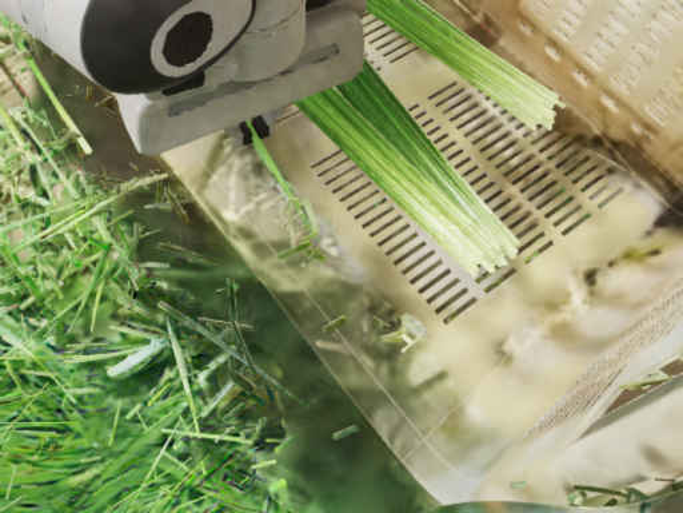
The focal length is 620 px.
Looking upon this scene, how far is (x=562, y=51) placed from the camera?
604mm

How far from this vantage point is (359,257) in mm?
528

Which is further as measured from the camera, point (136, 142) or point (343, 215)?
point (343, 215)

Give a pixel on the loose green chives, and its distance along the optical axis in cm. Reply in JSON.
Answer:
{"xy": [159, 436], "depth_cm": 47.2}

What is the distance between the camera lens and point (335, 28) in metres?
0.471

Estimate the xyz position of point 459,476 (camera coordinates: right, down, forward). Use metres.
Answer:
(0.083, 0.155, 0.440)

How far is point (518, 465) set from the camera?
35.8cm

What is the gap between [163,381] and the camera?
50.2cm

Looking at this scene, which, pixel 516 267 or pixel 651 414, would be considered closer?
pixel 651 414

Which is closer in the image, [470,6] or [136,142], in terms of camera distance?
[136,142]

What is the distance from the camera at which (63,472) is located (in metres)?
0.452

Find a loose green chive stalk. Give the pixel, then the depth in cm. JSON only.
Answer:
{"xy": [40, 76], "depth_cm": 62.8}

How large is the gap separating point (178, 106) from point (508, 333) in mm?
315

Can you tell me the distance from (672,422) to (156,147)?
0.396 meters

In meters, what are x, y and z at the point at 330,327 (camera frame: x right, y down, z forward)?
(-0.008, 0.050, 0.437)

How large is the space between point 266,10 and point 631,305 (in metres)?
0.367

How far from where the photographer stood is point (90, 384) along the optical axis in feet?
1.643

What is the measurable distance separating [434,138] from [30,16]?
37.4 cm

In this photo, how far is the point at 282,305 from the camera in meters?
0.510
